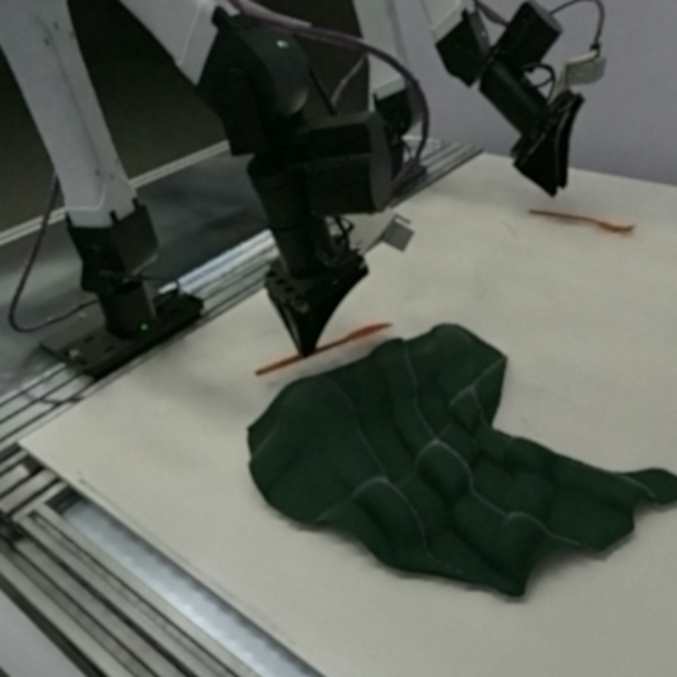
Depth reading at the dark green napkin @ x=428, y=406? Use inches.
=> I'd estimate 22.9 inches.
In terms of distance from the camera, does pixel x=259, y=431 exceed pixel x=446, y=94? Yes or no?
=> no
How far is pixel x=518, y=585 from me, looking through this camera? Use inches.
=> That's 14.8 inches.
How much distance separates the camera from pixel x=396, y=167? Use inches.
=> Roughly 43.0 inches.
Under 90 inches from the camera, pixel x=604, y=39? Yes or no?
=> yes
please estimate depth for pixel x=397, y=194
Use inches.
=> Its depth is about 44.6 inches.
